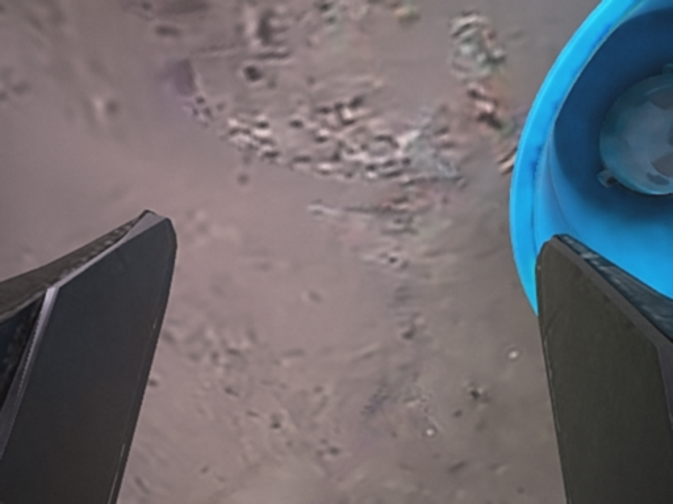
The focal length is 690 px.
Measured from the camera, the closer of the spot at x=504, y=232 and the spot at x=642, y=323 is the spot at x=642, y=323.
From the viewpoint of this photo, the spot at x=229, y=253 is 13.4 inches away.
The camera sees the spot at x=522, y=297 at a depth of 13.5 inches.
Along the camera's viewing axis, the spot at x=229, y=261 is 13.4 inches out.
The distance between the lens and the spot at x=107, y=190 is 13.0 inches.
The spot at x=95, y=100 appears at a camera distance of 12.3 inches.
